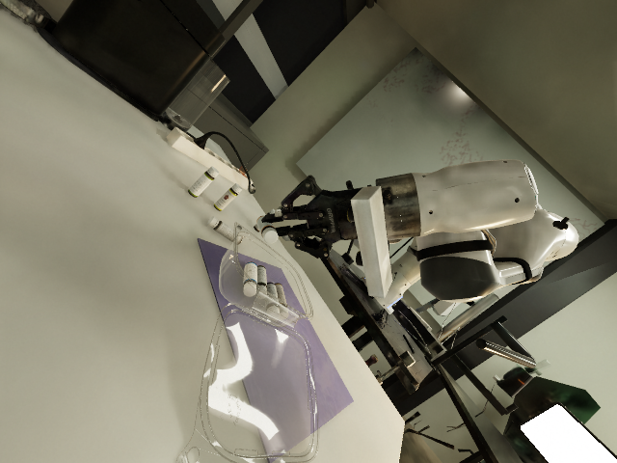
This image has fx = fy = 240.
0.9m — is the white power strip at (x=197, y=152) closer than that to the camera?
(A) No (B) Yes
B
2m — is the black coffee machine at (x=162, y=60) closer than that to the camera?
(A) No (B) Yes
B
0.22m — is the white bottle at (x=202, y=182) closer than that to the camera?
(A) No (B) Yes
A
0.6m — is the clear container at (x=252, y=366) closer than that to the camera?
(A) Yes (B) No
A
